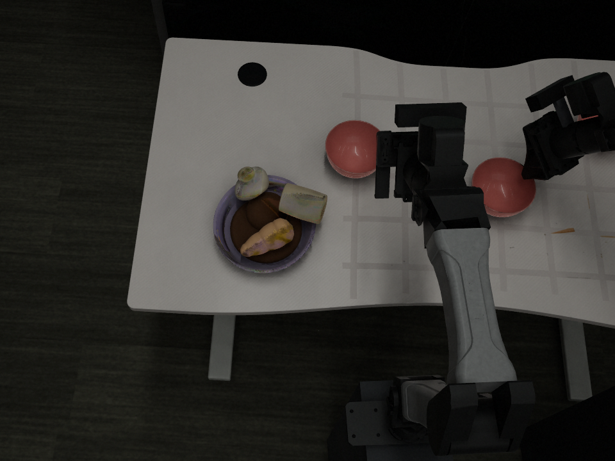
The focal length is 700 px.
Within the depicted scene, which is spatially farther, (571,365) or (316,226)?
(571,365)

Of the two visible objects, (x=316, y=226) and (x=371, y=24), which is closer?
(x=316, y=226)

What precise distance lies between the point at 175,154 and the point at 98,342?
77.6cm

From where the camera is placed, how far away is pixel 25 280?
1.963 metres

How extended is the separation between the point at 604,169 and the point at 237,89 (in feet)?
2.426

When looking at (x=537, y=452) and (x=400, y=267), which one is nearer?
(x=400, y=267)

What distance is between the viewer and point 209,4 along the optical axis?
5.898ft

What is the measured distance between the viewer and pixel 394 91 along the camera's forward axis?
144.6 centimetres

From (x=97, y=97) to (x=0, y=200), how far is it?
45.0cm

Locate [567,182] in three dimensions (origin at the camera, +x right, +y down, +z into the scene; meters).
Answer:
(0.499, -0.092, 1.379)

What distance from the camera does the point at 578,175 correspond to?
138.7 centimetres

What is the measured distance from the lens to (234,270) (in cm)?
126.6

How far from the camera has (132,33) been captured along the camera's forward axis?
234.2 centimetres

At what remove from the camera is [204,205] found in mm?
1316

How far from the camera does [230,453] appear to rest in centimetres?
180.4

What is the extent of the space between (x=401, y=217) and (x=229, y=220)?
0.322 m

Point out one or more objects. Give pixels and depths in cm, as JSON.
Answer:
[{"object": "tapered toy food", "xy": [278, 234], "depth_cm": 122.6}, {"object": "pink bowl", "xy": [355, 159], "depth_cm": 137.2}, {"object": "whitish toy food", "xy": [255, 178], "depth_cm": 126.1}, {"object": "toy swiss roll", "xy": [289, 200], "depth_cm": 124.0}]

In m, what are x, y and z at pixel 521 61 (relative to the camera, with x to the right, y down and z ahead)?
(0.581, -0.459, 1.942)
